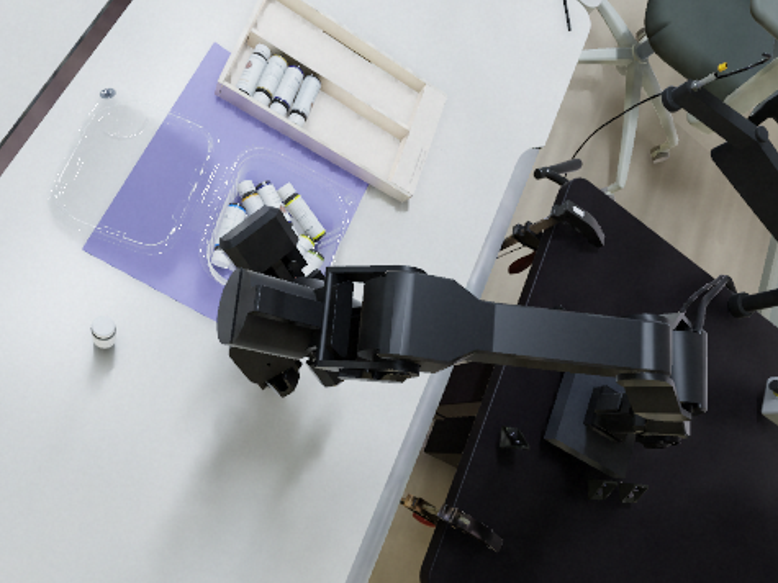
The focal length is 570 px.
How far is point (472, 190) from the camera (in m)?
0.87
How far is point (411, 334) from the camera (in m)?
0.39
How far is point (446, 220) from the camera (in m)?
0.85
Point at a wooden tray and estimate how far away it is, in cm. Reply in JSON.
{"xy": [398, 126], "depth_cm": 80.1}
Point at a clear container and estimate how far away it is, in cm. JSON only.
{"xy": [162, 166], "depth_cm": 65.7}
